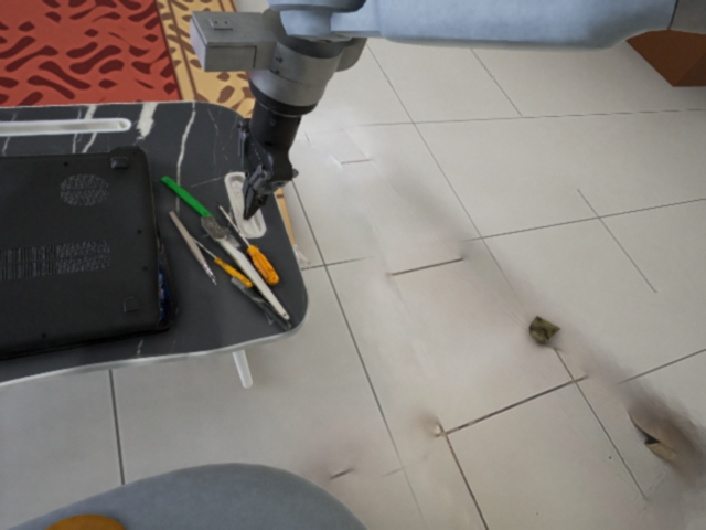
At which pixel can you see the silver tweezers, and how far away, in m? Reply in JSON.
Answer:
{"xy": [194, 250], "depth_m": 0.541}

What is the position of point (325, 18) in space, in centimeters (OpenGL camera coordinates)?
(-2.1, 18.9, -35.1)

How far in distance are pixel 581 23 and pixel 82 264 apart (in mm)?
485

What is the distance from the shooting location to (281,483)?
1.532 ft

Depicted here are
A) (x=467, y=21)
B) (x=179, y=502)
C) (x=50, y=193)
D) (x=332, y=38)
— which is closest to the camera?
(x=467, y=21)

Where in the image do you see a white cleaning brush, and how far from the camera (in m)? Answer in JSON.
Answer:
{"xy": [212, 229], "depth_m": 0.556}

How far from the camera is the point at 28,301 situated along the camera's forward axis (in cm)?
44.3

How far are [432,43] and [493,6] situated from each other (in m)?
0.053

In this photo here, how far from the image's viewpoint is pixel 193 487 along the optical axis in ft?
1.437

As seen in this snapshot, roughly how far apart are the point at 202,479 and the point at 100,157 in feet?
1.309

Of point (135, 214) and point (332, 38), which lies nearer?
point (332, 38)

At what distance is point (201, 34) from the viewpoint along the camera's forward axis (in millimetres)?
362

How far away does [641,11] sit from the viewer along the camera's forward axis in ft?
0.819

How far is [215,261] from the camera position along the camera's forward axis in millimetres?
545

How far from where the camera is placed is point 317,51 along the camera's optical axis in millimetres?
394

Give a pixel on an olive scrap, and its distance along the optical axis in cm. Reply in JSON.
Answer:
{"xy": [543, 332], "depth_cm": 94.9}

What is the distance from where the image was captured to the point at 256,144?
498mm

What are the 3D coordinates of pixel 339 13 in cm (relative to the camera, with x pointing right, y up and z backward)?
(-1.0, 19.0, -34.7)

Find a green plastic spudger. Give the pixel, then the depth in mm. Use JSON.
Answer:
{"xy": [173, 184], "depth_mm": 592}

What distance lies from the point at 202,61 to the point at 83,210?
0.250m

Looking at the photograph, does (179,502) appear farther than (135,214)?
No

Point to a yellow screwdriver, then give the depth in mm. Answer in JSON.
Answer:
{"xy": [267, 269], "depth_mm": 545}
